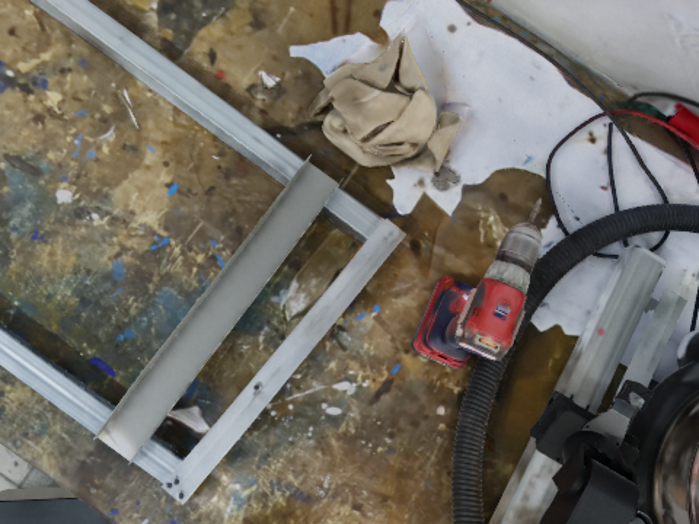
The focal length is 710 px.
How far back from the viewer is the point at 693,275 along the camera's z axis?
106.0cm

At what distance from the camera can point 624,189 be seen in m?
1.07

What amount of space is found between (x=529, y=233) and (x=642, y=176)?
1.245 feet

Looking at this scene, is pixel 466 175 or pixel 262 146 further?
pixel 466 175

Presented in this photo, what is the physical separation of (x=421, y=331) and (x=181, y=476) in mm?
364

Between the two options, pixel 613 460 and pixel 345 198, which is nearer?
pixel 613 460

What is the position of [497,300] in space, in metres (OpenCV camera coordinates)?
(0.160, 0.042, 0.776)

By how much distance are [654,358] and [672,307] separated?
76mm

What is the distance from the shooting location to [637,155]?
107.1 cm

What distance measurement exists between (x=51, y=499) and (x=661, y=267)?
1381 millimetres

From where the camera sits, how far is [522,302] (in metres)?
0.78

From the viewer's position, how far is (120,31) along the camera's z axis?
3.165 ft

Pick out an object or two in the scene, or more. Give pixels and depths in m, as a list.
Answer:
- metal stud (590, 354): 0.962 m
- silver metal bar (284, 354): 0.917 m
- metal track (289, 219): 0.948 m
- red cordless drill (465, 318): 0.789 m
- beige cloth rag (369, 96): 0.930 m

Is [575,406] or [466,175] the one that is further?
[466,175]

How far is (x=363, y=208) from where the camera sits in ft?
3.17

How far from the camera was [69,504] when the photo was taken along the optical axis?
1.61 m

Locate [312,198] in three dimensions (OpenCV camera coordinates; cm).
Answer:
(-5.0, -8.6, 95.6)

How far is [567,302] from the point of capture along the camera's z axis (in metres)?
1.03
